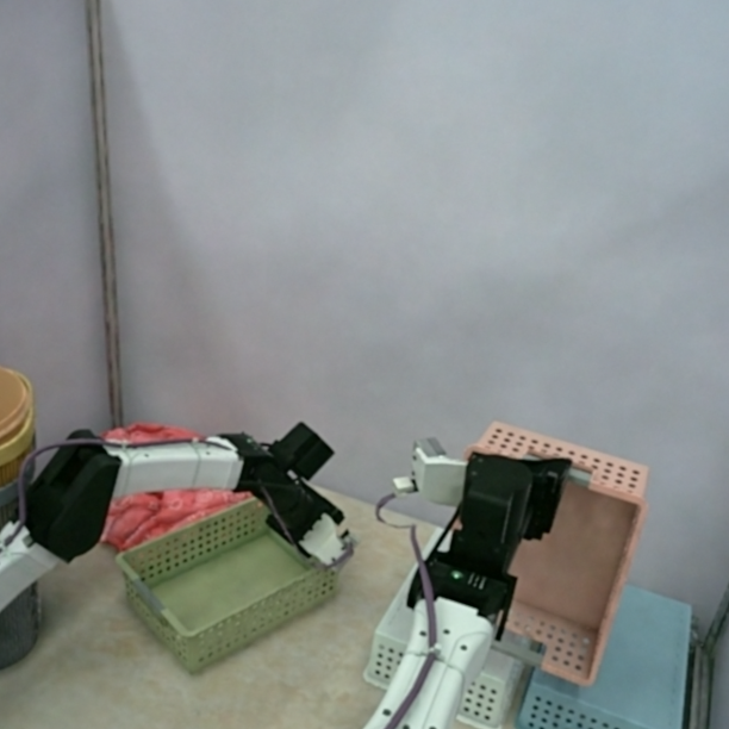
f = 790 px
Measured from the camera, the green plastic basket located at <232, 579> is 126.1 centimeters away.
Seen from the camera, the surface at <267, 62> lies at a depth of 125.9 centimeters.
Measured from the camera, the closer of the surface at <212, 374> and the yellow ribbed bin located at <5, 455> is the yellow ribbed bin located at <5, 455>.
